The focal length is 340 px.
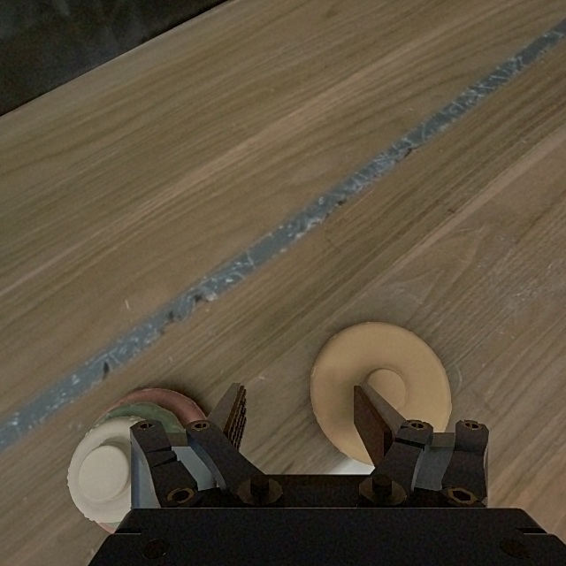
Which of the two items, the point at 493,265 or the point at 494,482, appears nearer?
the point at 494,482

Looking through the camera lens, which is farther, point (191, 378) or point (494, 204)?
point (494, 204)

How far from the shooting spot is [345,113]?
1.064 ft

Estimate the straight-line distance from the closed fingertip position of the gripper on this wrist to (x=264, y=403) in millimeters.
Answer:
66

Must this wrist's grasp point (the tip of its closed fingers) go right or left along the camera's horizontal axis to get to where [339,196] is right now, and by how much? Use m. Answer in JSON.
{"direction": "right", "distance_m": 0.039}

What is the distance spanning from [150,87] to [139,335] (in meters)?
0.245

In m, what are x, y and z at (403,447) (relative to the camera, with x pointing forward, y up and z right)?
(0.102, -0.049, 0.036)

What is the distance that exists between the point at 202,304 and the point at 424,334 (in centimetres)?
16.8

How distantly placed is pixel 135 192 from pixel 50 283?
0.328 ft

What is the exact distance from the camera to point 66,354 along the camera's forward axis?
0.252 metres

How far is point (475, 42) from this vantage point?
1.160ft

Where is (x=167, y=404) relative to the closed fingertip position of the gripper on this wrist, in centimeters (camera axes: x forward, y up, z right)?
(4.2, -1.7, -8.4)

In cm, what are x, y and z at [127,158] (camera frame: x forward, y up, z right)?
(31.0, 11.2, -14.0)

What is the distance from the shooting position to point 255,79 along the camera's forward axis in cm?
34.0

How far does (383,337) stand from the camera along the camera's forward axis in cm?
23.7

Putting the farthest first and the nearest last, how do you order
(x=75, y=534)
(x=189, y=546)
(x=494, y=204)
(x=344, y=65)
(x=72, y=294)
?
(x=344, y=65) > (x=494, y=204) > (x=72, y=294) > (x=75, y=534) > (x=189, y=546)

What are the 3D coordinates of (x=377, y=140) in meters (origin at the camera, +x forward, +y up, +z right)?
(0.314, 0.130, 0.086)

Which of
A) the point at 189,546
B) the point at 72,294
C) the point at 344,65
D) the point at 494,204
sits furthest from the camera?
the point at 344,65

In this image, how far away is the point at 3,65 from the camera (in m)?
0.300

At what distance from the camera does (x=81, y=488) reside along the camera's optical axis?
0.170m

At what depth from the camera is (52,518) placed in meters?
0.218

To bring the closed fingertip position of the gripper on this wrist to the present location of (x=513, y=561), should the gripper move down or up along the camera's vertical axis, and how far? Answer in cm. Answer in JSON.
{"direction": "up", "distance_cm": 1.7}

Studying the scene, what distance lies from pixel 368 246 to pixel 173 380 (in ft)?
0.593

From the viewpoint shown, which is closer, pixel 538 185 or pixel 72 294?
pixel 72 294

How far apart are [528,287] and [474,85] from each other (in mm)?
208

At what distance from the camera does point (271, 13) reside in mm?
370
